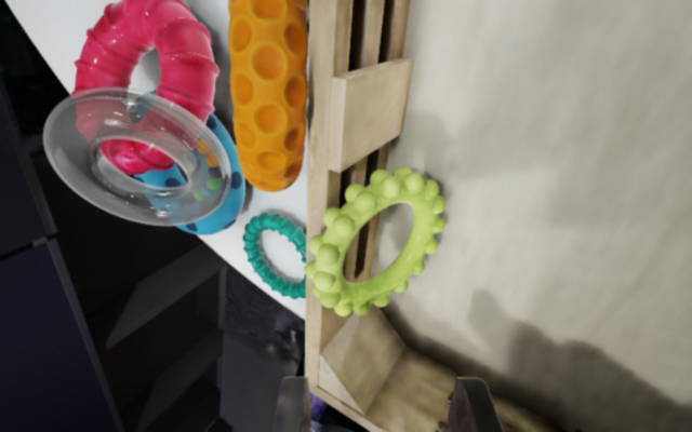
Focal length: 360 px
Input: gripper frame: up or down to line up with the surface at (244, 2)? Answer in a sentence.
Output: The gripper should go up.
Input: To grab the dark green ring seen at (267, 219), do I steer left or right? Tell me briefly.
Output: Hmm, left.
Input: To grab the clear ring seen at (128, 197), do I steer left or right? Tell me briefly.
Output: Hmm, left.
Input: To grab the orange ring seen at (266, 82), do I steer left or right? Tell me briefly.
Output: Hmm, left.
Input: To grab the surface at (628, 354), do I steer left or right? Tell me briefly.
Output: Hmm, right.
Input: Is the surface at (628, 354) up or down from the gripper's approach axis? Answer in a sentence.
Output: Move the gripper down.
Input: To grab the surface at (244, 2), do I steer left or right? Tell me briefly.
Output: Hmm, left.
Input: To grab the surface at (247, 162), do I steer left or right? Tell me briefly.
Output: Hmm, left.
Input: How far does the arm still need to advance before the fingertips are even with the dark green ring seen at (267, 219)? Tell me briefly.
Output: 5 inches more.
